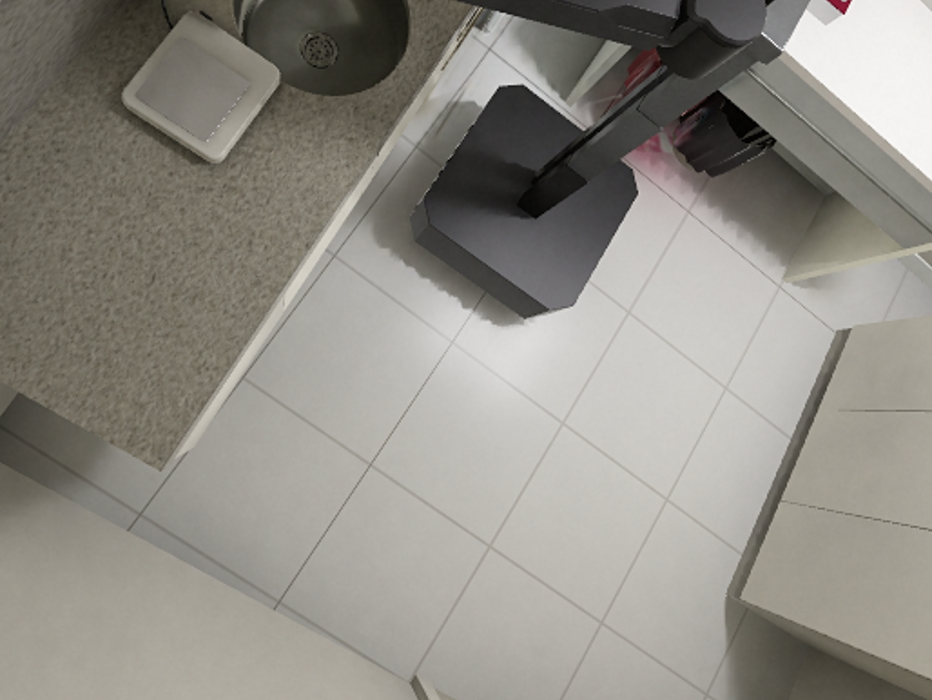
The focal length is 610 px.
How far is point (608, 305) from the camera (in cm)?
233.3
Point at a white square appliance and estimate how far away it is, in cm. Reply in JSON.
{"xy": [205, 73], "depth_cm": 111.8}
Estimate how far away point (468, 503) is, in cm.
211.8
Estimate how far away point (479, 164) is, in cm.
198.7
